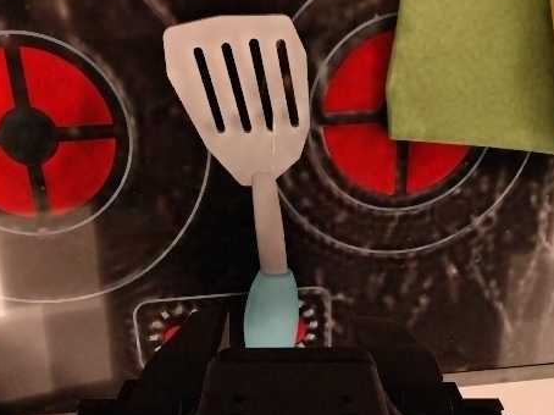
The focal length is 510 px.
- the point at (94, 355) in-plane TCP correction: 0.067 m to the left / 0.017 m down
- the point at (205, 287) L/R of the gripper: left
- the grey spatula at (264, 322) depth from viewpoint: 0.169 m
- fingertips to the point at (94, 355) along approach axis: 0.012 m
- gripper lateral delta to the grey spatula: 0.008 m to the left
- the point at (205, 287) distance to camera: 0.172 m
